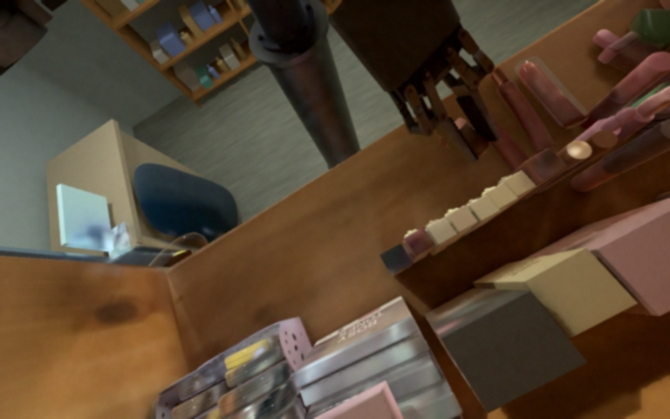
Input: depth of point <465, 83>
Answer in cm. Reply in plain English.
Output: Roughly 25.3 cm from the viewpoint.
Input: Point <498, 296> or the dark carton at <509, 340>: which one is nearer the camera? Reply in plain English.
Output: the dark carton at <509, 340>
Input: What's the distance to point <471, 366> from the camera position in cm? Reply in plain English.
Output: The depth is 15.5 cm.
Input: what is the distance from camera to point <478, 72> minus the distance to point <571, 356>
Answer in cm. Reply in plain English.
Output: By about 10.6 cm.
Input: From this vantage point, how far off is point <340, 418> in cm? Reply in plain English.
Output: It's 16.4 cm away.
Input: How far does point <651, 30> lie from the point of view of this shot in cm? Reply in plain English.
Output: 29.8 cm.
